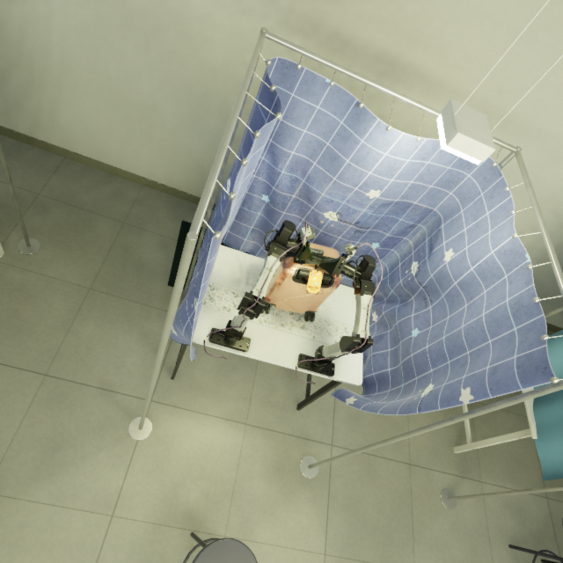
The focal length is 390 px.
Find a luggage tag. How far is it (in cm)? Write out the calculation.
Position in the image: (316, 273)
Endpoints: (312, 292), (317, 269)
Apparent size = sqrt((317 - 312)^2 + (292 - 269)^2) = 24 px
Physical size: about 11.0 cm
Distance = focal length * physical size / apparent size = 390 * 11.0 / 24 = 178.8 cm
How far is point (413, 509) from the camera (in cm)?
256.9
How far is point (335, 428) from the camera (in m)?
2.67
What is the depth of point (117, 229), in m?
2.87
